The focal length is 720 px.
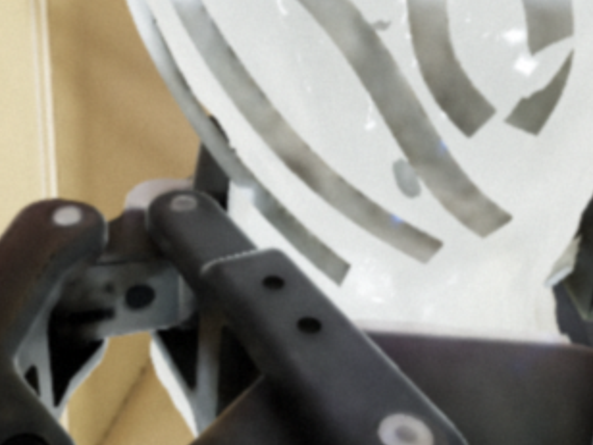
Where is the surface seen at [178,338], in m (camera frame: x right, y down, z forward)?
(-0.021, 0.019, 0.127)

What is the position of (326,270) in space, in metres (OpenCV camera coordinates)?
(0.005, 0.007, 0.128)

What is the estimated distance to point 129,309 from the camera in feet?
0.396

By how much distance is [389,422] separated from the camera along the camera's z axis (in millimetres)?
79

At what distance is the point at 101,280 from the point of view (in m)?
0.115

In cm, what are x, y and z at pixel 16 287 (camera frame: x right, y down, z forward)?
(-3.9, 0.9, 9.9)

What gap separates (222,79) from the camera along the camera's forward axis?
0.110 metres

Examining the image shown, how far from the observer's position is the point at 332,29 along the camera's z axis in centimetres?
9.6

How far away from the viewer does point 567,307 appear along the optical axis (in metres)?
0.391

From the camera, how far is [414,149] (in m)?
0.103

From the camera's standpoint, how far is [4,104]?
324 millimetres

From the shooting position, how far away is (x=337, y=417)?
3.15 inches
